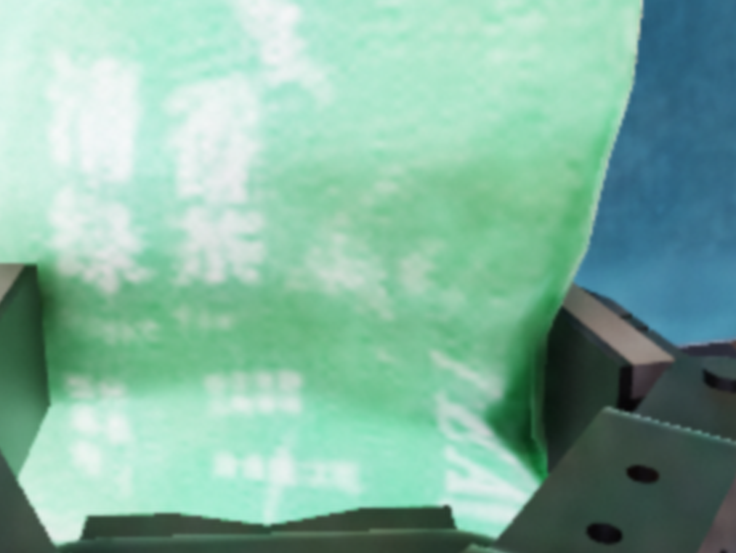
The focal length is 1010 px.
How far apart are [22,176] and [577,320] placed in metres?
0.076

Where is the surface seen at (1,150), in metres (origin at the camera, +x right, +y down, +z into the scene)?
(-0.050, -0.017, 0.135)

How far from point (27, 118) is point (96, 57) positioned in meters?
0.013

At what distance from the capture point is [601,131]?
0.120m

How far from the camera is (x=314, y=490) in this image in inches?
5.69

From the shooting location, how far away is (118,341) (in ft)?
0.467

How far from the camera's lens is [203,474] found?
148 mm

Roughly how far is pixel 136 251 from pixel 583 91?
0.062m

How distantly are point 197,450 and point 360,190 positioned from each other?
4.7 cm

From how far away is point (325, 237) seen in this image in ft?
0.427

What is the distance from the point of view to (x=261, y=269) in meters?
0.134

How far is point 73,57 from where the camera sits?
13.0cm

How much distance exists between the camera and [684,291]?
24.7 centimetres

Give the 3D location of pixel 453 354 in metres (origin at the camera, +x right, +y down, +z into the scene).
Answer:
(0.010, 0.009, 0.127)

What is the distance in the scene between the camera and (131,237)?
13.6 centimetres

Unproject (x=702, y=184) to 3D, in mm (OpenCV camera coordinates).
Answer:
(77, -21, 238)
